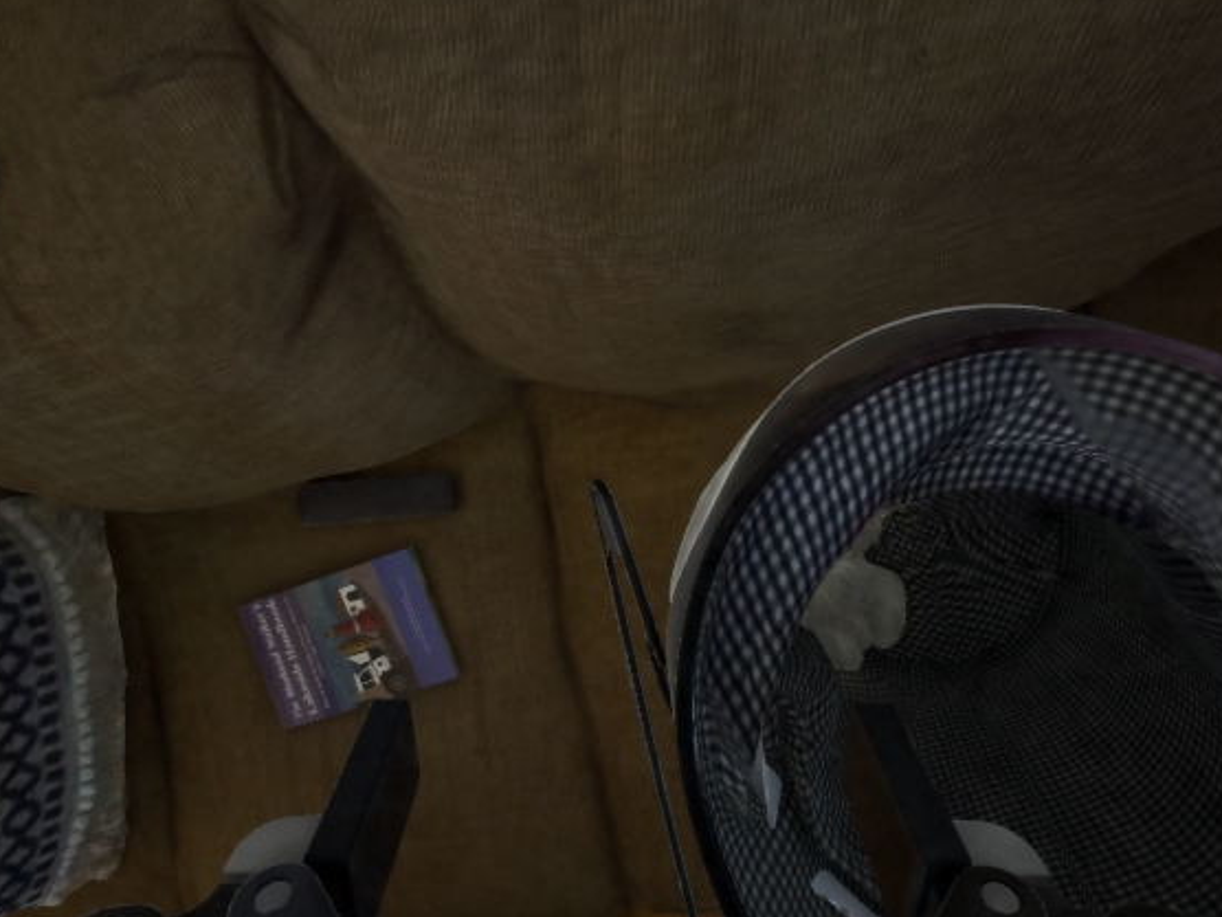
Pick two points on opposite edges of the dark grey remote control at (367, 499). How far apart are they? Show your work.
True size ≈ 18.0 cm
Edge pixels: (296, 506), (454, 491)
Size in the image = √((454 - 296)² + (506 - 491)²) = 159 px
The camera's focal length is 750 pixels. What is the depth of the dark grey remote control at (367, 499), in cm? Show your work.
Depth = focal length · true size / size in the image = 750 · 18.0 / 159 = 84.9 cm
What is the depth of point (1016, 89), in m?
0.351
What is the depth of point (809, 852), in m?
0.381
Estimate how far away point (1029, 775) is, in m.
0.577
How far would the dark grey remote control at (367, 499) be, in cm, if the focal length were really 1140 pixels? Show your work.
Depth = focal length · true size / size in the image = 1140 · 18.0 / 159 = 129.1 cm
